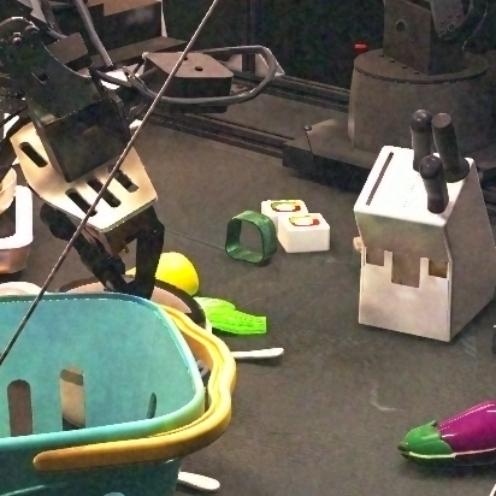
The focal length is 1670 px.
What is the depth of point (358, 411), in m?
1.139
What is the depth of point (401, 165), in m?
1.223
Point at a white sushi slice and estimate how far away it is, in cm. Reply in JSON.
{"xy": [312, 231], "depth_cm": 140.3}
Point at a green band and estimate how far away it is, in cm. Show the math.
Location: (266, 225)
Edges: (251, 210), (251, 263)
Apparent size = 263 - 210 = 53 px
Physical size ≈ 4.4 cm
Depth = focal length × physical size / apparent size = 1670 × 4.4 / 53 = 138.6 cm
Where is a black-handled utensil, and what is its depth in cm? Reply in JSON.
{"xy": [448, 142], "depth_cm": 117.1}
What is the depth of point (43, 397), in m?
1.009
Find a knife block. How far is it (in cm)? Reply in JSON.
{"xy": [419, 254], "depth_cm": 121.7}
